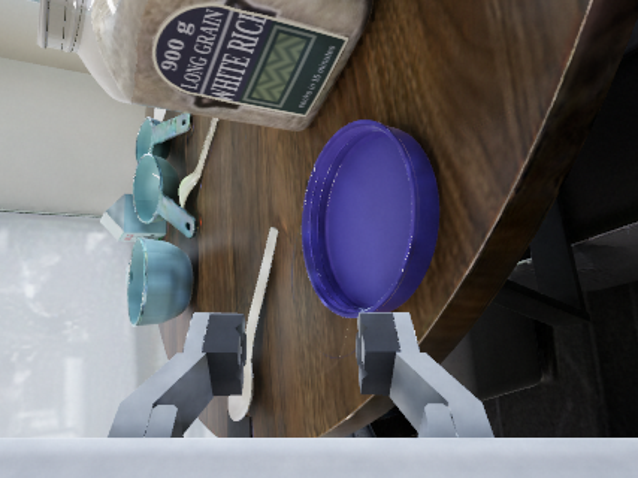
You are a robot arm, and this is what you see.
how much farther the wooden spoon at pixel (238, 407) is than the purple lid at pixel (387, 174):
5.3 inches
the large teal measuring cup at pixel (156, 302) depth:
18.7 inches
depth of the fork at pixel (190, 182):
20.2 inches
